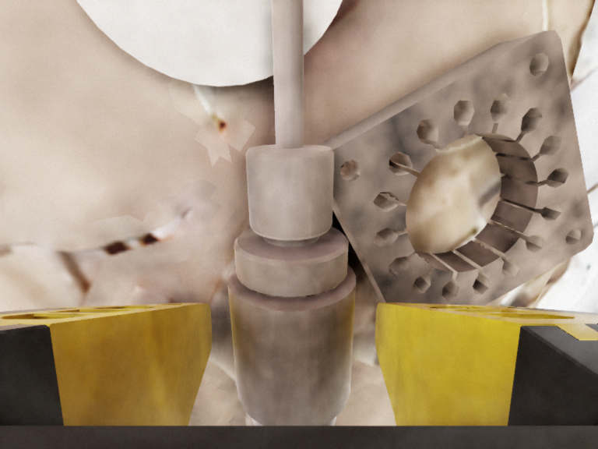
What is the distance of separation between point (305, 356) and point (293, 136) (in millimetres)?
53

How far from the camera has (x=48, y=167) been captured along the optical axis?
0.087 m

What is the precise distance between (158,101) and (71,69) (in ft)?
0.066

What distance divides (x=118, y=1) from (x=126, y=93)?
2.0cm

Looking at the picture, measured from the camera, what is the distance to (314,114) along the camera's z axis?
95mm

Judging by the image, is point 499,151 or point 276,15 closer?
point 276,15

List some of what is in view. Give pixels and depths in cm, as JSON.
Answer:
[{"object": "armature", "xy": [288, 203], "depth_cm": 7.6}, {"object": "brown square metal stator", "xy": [511, 88], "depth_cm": 8.6}]

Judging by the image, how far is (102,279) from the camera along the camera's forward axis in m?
0.099

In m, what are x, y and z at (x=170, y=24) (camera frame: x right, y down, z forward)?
(-0.029, -0.045, 0.076)

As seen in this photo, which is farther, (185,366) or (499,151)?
(499,151)

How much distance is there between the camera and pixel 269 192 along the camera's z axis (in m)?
0.076

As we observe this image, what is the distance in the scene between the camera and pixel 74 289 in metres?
0.098

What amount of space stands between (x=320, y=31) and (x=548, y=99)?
0.063 m

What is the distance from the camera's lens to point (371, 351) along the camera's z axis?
0.119 meters

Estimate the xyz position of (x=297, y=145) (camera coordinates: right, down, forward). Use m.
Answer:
(0.000, -0.019, 0.079)

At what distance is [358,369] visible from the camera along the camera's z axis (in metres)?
0.119

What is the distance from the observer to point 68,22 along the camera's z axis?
0.255ft
